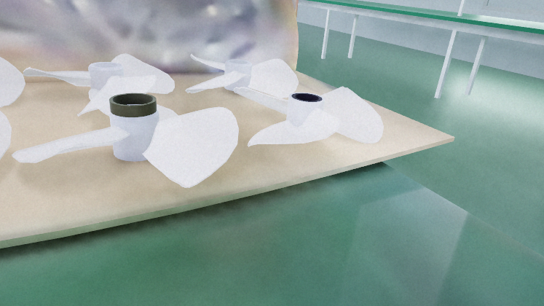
From the viewpoint of this photo, the dark ring at column 126, row 109 is 224 mm away.
Seen from the camera, point column 272, row 56 lies at a depth of 523 mm.
The segment joining the white fan blade at column 215, row 134 and the dark ring at column 126, row 109 has a length of 56 mm.
The estimated depth of point column 261, row 28 from the camera is 509 mm.
